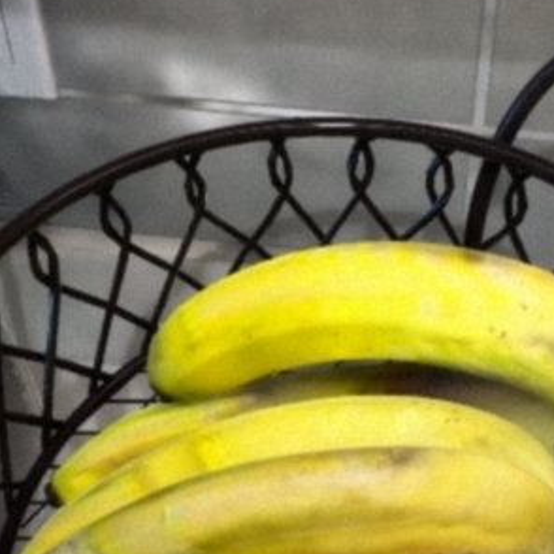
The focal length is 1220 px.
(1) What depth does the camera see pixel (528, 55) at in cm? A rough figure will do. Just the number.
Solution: 60
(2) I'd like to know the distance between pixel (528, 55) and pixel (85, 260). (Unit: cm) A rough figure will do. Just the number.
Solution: 29
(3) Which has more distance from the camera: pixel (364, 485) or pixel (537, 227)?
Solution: pixel (537, 227)
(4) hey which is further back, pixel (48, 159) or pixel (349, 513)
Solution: pixel (48, 159)
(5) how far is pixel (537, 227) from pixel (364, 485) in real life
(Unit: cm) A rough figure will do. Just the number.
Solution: 39
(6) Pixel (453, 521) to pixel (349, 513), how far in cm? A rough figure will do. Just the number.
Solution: 3
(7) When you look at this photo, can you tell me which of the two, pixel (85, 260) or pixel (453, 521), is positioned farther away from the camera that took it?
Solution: pixel (85, 260)
